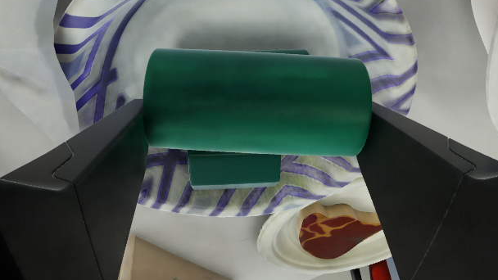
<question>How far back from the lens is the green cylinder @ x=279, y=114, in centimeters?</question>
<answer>I'd estimate 9.5 cm.</answer>
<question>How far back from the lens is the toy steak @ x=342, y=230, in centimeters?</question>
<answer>I'd estimate 25.9 cm.</answer>
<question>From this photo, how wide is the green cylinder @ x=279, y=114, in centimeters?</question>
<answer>The green cylinder @ x=279, y=114: about 2.7 cm.</answer>
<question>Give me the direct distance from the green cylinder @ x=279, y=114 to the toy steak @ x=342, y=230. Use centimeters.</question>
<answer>Somewhere around 20.5 cm.</answer>
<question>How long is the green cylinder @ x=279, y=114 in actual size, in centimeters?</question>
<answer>It's 6.0 cm long.</answer>
